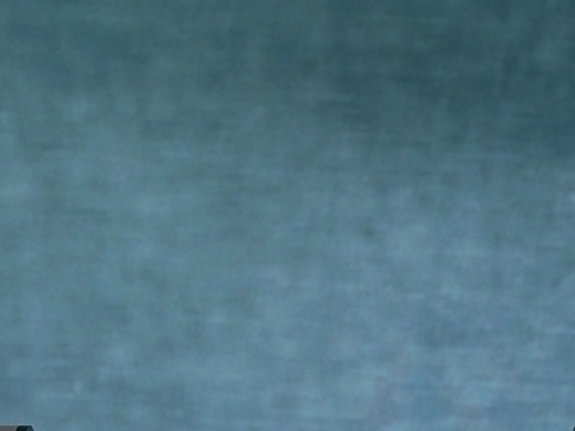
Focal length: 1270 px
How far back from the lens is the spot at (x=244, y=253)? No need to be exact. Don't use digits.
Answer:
thirty-five centimetres
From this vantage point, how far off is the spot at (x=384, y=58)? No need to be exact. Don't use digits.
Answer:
thirty-four centimetres
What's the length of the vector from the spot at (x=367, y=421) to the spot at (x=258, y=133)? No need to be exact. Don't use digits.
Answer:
nine centimetres
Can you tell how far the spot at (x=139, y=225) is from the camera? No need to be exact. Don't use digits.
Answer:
thirty-five centimetres
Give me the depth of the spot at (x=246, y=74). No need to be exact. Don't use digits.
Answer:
thirty-four centimetres
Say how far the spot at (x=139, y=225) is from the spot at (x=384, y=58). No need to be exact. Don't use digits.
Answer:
eight centimetres
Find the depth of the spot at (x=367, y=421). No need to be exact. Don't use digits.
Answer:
thirty-seven centimetres
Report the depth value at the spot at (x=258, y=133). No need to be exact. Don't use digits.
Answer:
thirty-four centimetres
